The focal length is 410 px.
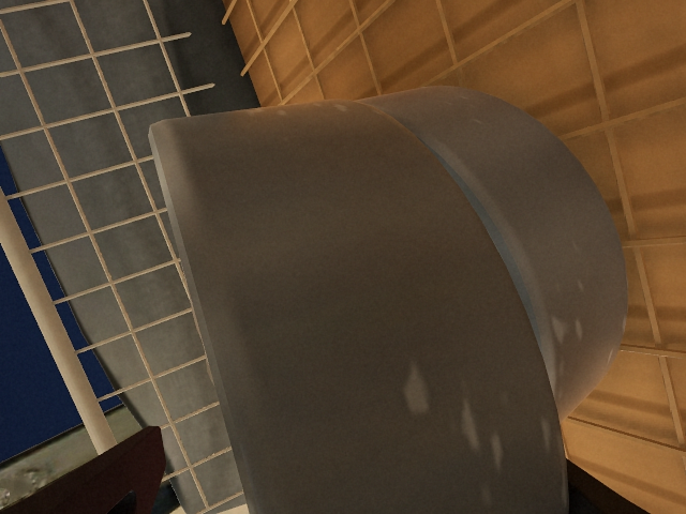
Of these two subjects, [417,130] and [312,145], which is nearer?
[312,145]

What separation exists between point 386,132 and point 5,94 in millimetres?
367

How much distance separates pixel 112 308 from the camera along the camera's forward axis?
1.134 ft

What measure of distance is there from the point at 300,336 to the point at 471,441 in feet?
0.097

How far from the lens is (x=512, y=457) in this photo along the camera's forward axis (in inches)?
2.44

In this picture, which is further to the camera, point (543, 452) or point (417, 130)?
point (417, 130)

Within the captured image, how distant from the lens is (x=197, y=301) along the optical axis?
2.16 inches

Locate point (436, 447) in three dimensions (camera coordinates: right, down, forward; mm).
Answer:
(13, 27, 57)

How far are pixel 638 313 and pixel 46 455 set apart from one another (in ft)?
2.624

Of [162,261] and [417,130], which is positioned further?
[162,261]

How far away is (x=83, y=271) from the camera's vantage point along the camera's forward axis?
0.344 m

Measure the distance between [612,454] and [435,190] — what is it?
0.153 m

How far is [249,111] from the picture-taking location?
0.300 ft

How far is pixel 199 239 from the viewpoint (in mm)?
58

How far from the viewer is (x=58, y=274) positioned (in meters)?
0.362

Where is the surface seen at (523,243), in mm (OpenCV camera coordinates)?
(45, -3, 102)

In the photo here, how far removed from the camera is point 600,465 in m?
0.165

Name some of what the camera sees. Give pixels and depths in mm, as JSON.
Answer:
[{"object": "white wire basket", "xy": [88, 403], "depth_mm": 273}]
